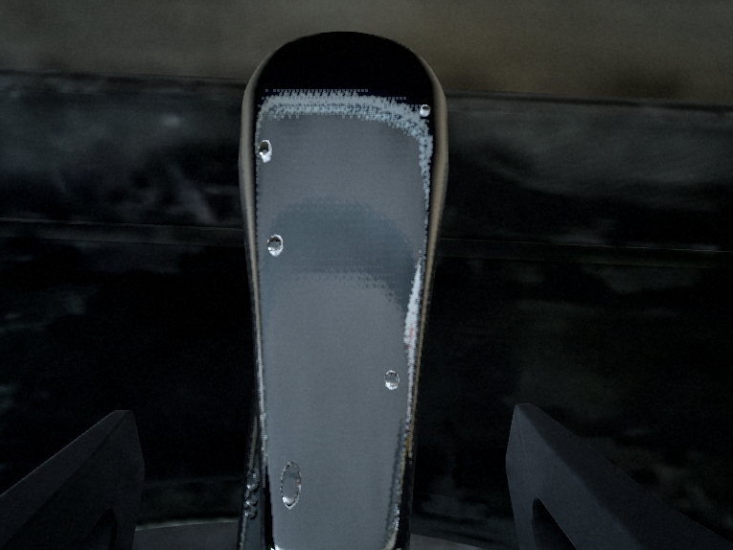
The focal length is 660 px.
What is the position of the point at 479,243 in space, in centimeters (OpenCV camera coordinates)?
(4.9, -1.4, 29.0)

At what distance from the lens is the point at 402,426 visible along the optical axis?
0.109 meters

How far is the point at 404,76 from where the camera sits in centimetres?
15.2

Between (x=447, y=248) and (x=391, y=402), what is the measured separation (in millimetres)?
184

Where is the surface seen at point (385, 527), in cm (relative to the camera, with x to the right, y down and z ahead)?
(0.3, 3.7, 9.8)

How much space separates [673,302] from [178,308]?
202 mm

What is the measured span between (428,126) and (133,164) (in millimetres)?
159

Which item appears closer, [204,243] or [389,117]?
[389,117]

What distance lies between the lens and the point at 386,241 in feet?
0.425

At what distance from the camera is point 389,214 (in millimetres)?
133

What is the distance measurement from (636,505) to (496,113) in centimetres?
19.2

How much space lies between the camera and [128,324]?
10.10 inches

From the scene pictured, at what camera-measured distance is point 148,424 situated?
0.743 feet

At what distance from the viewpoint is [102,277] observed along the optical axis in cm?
27.3

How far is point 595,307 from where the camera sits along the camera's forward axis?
0.893 ft

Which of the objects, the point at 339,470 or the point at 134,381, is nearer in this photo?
the point at 339,470

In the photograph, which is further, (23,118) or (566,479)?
(23,118)
